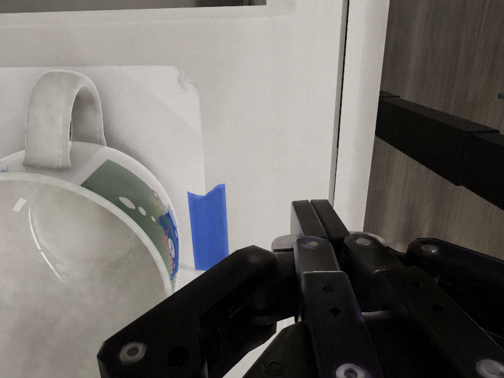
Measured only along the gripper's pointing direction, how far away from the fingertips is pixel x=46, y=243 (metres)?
0.073 m.
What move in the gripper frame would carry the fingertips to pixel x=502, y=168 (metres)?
0.282 m right, then 0.066 m down, then 0.273 m forward.
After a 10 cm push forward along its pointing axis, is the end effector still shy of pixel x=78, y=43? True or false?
False.
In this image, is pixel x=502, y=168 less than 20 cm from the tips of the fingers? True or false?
False.
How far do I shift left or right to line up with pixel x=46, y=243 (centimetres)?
14.9 cm left.
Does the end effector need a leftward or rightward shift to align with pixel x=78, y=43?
Left.
